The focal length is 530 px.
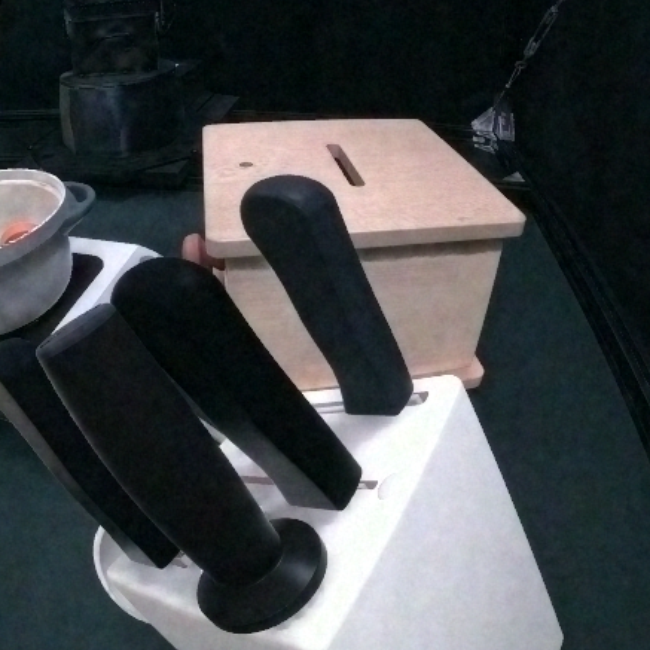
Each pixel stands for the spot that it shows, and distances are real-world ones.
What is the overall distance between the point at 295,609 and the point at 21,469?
0.219 meters

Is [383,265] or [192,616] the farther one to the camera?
[383,265]

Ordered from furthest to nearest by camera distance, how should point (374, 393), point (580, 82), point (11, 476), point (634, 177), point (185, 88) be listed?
1. point (185, 88)
2. point (580, 82)
3. point (634, 177)
4. point (11, 476)
5. point (374, 393)

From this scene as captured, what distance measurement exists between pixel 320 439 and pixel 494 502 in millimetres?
58

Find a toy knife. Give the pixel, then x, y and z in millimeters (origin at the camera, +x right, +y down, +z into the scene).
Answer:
[268,432], at (-9, 17, 84)

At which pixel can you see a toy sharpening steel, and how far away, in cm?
(152, 411), 6.6 cm

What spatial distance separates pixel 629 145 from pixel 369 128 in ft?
0.635

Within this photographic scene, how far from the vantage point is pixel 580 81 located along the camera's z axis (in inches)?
15.62

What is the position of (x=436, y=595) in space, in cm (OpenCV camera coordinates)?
(2.3, 5.4, 9.6)

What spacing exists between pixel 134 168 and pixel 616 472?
1.449 feet

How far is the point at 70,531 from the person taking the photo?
0.697 ft

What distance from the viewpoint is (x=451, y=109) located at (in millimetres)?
616

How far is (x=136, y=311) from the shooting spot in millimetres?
76

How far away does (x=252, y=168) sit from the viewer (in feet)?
0.862

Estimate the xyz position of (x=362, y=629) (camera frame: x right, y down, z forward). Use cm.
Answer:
(0.7, 5.0, 7.7)

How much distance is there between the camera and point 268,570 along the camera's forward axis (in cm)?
7.7

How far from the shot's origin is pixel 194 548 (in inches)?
2.84

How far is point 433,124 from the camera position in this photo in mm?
614

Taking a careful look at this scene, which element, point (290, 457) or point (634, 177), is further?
point (634, 177)
